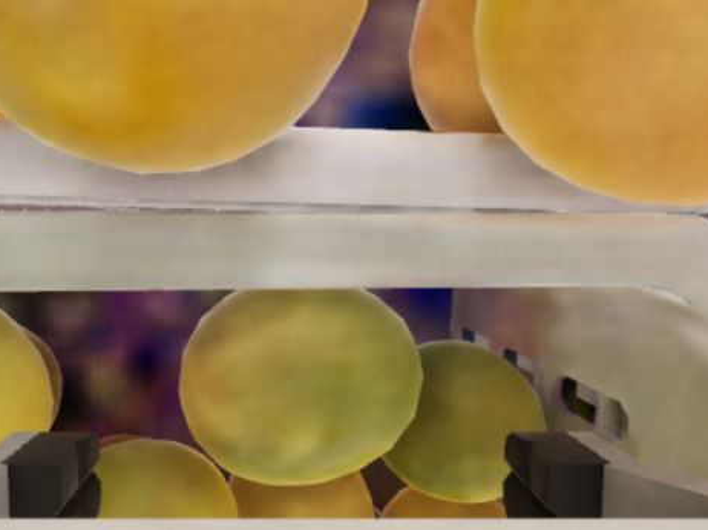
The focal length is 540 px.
Which way, up or down in the wrist camera picture, should the jaws move so they point straight at point (704, 222)? -> up
Which way, up or down in the wrist camera picture, should the jaws move so they point straight at point (402, 498)? -> down
You're trying to reach the yellow-green fruit at (252, 394). Move left or right? -> left
Ignoring left-right and up-down, how far ahead of the fingers along the gripper's pointing direction is the yellow-green fruit at (252, 394)? I need it in centimeters. Digits only. -> 2
Fingertips to point (160, 454): how far? I need it in centimeters. Digits only. -> 7
